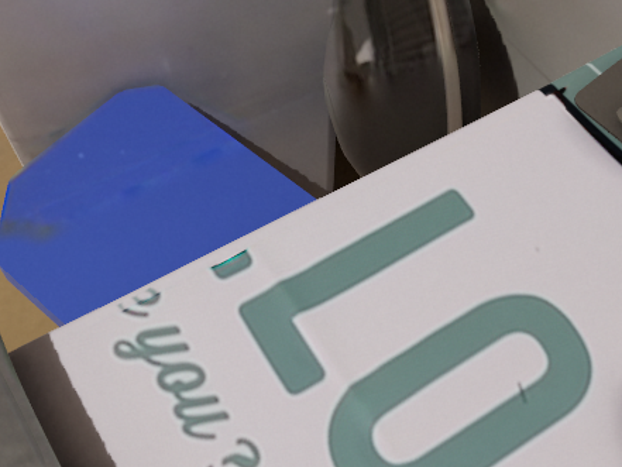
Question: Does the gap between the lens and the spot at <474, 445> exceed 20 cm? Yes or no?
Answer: yes

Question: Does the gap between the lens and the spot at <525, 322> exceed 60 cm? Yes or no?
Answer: no

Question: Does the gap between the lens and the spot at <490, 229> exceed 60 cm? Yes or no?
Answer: no

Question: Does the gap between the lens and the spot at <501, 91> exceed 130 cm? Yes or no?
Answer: no

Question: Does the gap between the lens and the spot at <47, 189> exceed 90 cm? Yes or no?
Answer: no

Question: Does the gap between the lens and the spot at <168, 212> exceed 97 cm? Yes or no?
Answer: no

